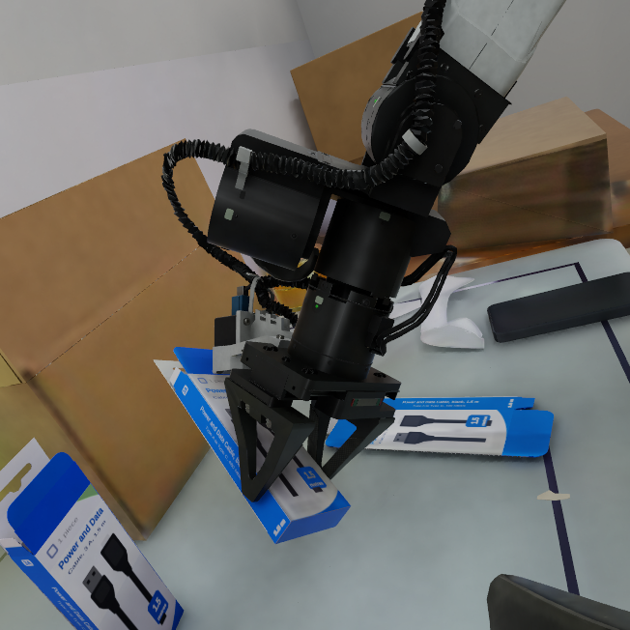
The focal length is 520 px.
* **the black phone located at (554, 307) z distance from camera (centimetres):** 61.3
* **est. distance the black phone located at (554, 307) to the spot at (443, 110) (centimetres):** 41.5
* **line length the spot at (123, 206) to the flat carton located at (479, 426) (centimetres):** 44.4
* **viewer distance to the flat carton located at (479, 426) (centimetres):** 48.6
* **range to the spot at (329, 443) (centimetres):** 54.2
